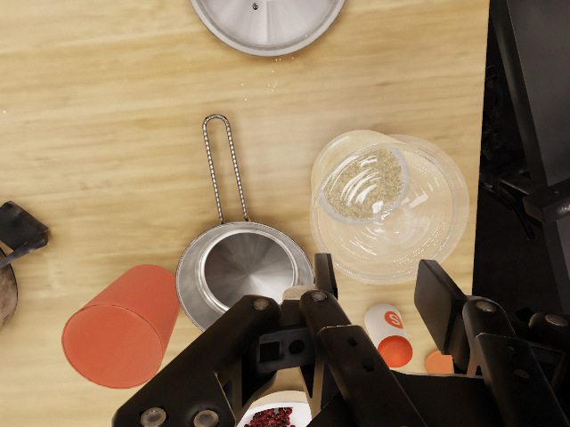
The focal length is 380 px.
Input: Measure the orange-red cup @ (x=101, y=350) to the small black clip @ (x=12, y=219), straight line. Report lengths in m. Use a full sentence.
Output: Measured in 3D, the distance from the orange-red cup @ (x=101, y=350) to the small black clip @ (x=12, y=219) is 0.138 metres.
Input: From the camera, how far is the clear lid @ (x=399, y=185)? Report lengths in m. Tell me briefly.
Output: The clear lid @ (x=399, y=185) is at a depth of 0.215 metres.
Input: Is the orange-red cup @ (x=101, y=350) at less than 0.45 metres from the camera? Answer yes or no.
Output: Yes.
Input: Tell which is farther away: the white shaker @ (x=383, y=329) or the surface at (x=479, y=380). Use a full sentence.
Output: Out of the white shaker @ (x=383, y=329) and the surface at (x=479, y=380), the one further from the camera is the white shaker @ (x=383, y=329).
Input: Guess how far the silver pan @ (x=266, y=269) is from the lens. Report lengths in m. Use a full sentence.
Output: The distance from the camera to the silver pan @ (x=266, y=269) comes out to 0.347 metres.
Input: If I'm looking through this camera, how far away is the surface at (x=85, y=20)? Report lengths in m. Use a full sentence.
Output: Along the camera's viewing axis, the surface at (x=85, y=20) is 0.287 metres out.
Input: I want the depth gap: how far behind the surface at (x=216, y=95) is the surface at (x=378, y=305)? Report lengths in m. Use a full sentence.
Output: The depth of the surface at (x=378, y=305) minus the depth of the surface at (x=216, y=95) comes out to 0.051 metres.
